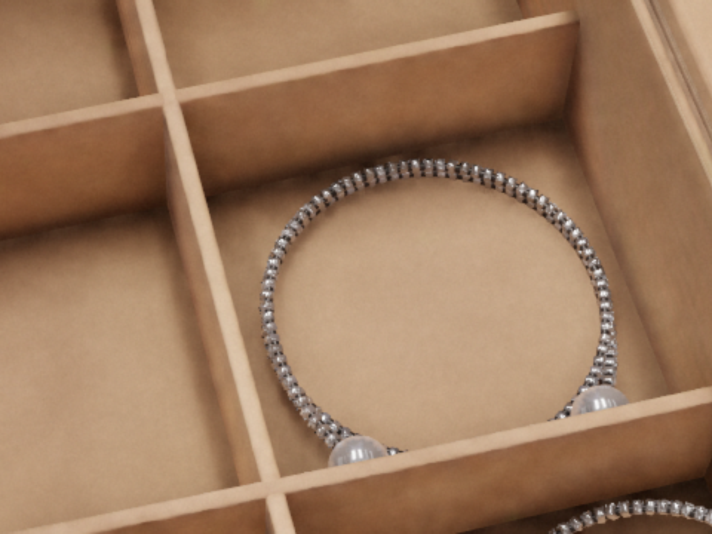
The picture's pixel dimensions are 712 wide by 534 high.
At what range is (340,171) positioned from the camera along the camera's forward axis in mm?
426

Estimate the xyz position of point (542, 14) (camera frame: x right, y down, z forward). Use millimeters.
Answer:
(37, -50, 434)

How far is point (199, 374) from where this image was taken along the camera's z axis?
1.317ft

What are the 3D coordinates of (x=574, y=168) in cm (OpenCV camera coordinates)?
(4.3, -1.9, 42.9)

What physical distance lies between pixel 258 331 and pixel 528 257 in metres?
0.054

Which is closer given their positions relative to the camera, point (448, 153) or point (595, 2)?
point (595, 2)

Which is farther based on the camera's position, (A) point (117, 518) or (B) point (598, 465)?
(B) point (598, 465)

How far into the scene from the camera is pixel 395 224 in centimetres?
42.1

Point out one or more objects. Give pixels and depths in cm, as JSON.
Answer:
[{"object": "silver bracelet", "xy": [594, 399], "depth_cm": 38.8}]

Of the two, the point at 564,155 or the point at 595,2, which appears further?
the point at 564,155

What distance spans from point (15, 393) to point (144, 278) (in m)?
0.034

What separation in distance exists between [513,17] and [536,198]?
0.047 metres

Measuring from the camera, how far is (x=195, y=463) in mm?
392

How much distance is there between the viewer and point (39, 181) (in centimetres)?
40.2

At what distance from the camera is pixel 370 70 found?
40.3 centimetres

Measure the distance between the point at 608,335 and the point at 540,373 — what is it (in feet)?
0.047

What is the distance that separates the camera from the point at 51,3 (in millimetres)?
445

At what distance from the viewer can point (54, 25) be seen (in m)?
0.442
